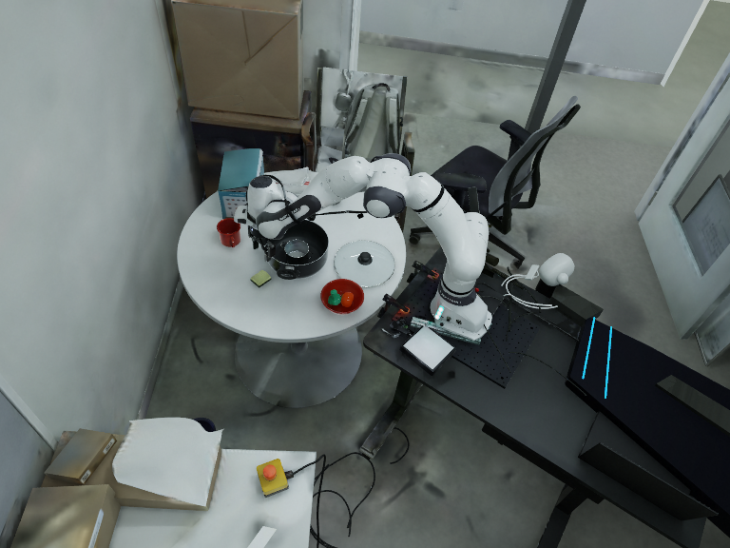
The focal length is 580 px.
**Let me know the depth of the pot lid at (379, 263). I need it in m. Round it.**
2.3 m.

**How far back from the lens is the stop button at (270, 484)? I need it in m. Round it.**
1.7 m.

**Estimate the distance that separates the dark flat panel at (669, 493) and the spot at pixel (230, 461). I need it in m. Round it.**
1.3 m.

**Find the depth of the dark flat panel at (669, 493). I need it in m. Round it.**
1.5 m.

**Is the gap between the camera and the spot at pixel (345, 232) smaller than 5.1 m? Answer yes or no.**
Yes.

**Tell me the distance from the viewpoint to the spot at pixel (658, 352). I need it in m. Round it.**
2.0 m.

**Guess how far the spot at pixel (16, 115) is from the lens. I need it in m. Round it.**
1.5 m.

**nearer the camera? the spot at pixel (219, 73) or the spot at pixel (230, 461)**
The spot at pixel (230, 461).

